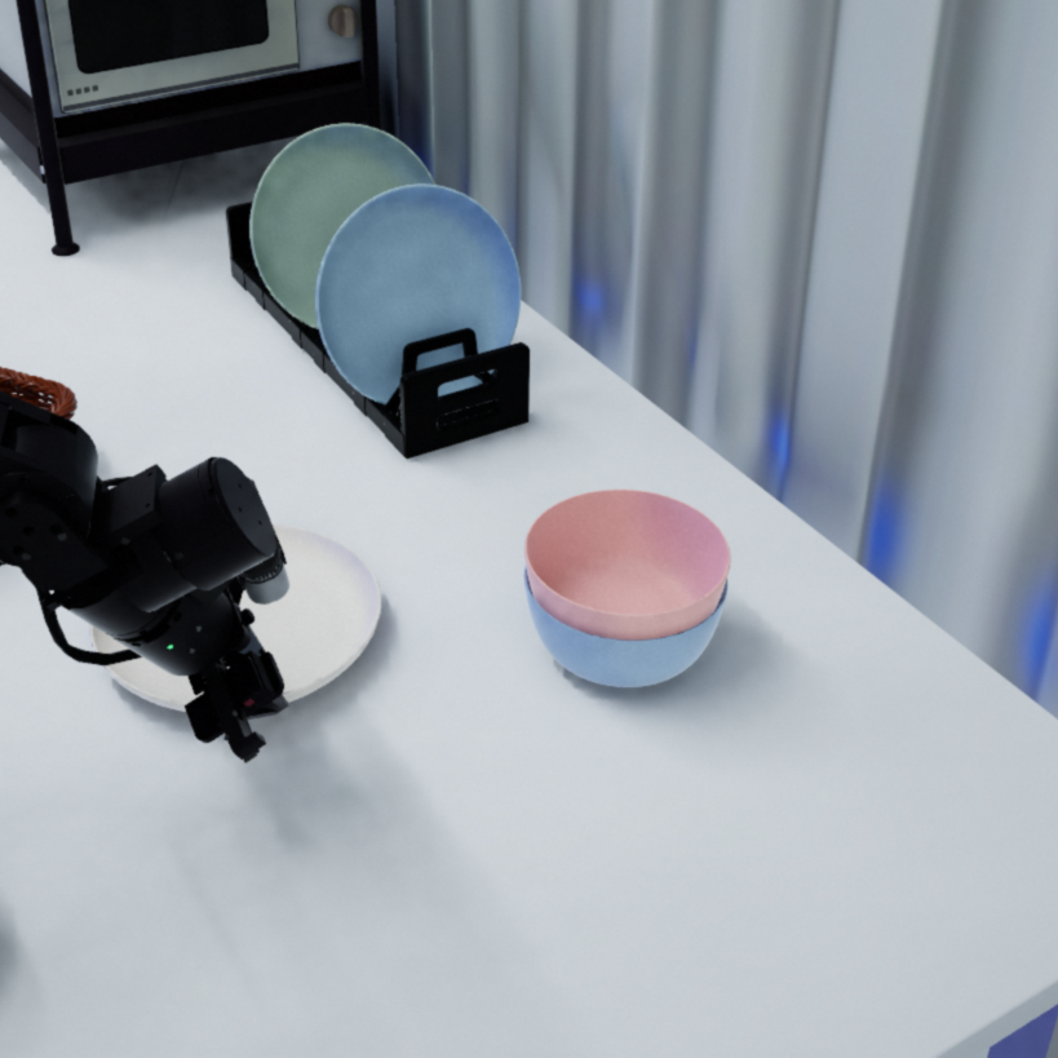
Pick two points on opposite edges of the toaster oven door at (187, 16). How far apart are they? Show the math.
Real span ≈ 27.7 cm
Edge pixels: (49, 38), (295, 0)
Span in pixels = √((295 - 49)² + (38 - 0)²) = 249 px
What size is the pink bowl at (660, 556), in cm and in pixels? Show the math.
Real span ≈ 14.1 cm
Edge pixels: (525, 564), (729, 564)
Span in pixels = 729 - 525 = 204 px
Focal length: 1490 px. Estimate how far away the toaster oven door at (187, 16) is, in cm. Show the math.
Distance = focal length · real span / span in pixels = 1490 · 27.7 / 249 = 165.8 cm
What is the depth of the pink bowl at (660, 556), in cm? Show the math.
Distance = focal length · real span / span in pixels = 1490 · 14.1 / 204 = 103.0 cm
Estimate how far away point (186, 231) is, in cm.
167.8
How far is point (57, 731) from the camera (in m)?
0.988
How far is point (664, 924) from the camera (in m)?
0.853
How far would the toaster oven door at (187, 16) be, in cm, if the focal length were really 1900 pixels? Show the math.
Distance = focal length · real span / span in pixels = 1900 · 27.7 / 249 = 211.4 cm
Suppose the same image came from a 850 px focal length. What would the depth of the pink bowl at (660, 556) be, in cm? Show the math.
Distance = focal length · real span / span in pixels = 850 · 14.1 / 204 = 58.8 cm
